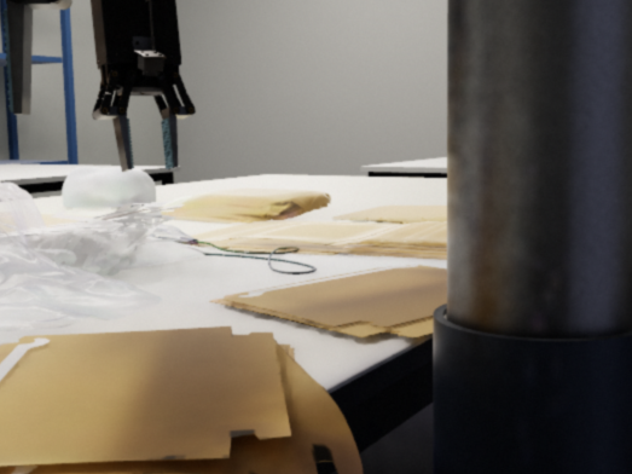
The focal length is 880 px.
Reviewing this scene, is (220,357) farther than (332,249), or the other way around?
(332,249)

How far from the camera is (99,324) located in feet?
2.767

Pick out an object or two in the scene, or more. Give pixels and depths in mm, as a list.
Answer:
- brown sheet (132, 396): 582 mm

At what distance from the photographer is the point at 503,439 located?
0.581 m

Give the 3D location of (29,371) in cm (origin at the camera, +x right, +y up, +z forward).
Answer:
(-20.7, -9.7, 64.5)

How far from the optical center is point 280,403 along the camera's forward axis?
0.561 meters

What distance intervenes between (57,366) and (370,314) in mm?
294

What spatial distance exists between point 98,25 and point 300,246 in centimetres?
44.0

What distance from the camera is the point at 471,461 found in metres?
0.599

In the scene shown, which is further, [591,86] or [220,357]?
[220,357]

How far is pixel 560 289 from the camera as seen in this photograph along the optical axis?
56.7 centimetres

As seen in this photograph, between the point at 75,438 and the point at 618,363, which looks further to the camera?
the point at 618,363

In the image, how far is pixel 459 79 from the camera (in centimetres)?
59.4

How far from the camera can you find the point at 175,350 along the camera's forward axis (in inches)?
27.48

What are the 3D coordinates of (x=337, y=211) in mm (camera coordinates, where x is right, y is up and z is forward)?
(46, 55, 1875)

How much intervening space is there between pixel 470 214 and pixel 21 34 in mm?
303

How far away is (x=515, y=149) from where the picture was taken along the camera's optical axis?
0.564 meters
